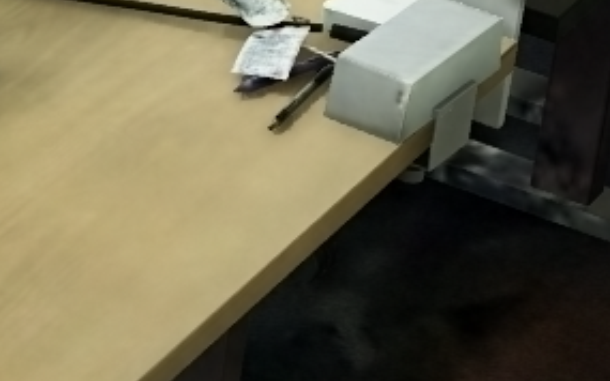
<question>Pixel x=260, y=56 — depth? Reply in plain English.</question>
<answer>Roughly 3.89 metres from the viewpoint.</answer>
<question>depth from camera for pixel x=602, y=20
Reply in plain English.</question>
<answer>That's 5.29 metres.</answer>
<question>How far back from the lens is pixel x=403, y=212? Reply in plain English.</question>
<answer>Approximately 5.41 metres.</answer>
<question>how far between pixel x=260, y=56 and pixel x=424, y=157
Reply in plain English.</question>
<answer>About 0.17 metres.</answer>
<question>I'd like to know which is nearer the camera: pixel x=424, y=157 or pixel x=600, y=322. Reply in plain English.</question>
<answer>Pixel x=424, y=157, by the look of it.</answer>
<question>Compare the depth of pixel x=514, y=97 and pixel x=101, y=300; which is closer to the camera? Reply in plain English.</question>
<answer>Pixel x=101, y=300, I think.</answer>
